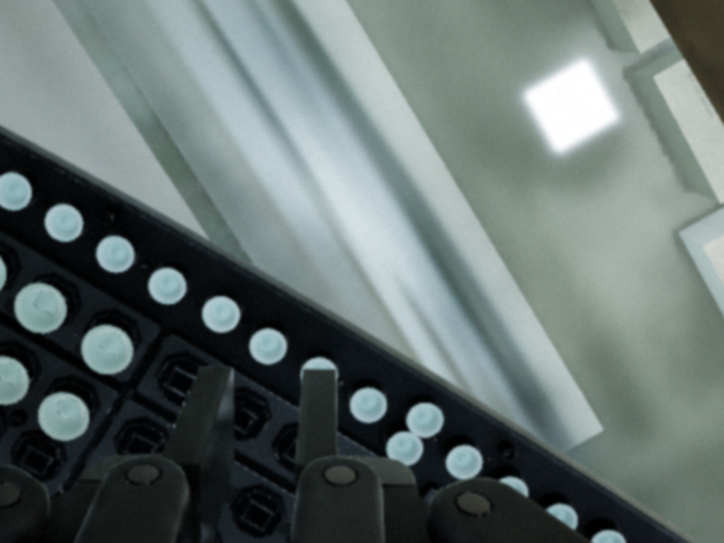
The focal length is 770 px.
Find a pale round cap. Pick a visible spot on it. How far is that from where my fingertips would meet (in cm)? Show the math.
Where the fingertips would meet: pixel (268, 413), depth ≈ 15.7 cm
Pale round cap: pixel (35, 308), depth ≈ 20.4 cm
Ahead = object depth - fingertip depth = 20.4 - 15.7 = 4.7 cm
Right of the fingertips ≈ -6.5 cm
Down from the fingertips ≈ -1.3 cm
Total distance = sqrt(ahead^2 + right^2 + down^2) = sqrt(4.7^2 + (-6.5)^2 + (-1.3)^2) = 8.1 cm
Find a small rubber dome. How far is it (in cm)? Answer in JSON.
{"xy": [5, 188], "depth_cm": 20.2}
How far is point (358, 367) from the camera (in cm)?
21.2
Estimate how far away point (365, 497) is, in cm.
10.5
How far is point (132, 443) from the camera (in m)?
0.214
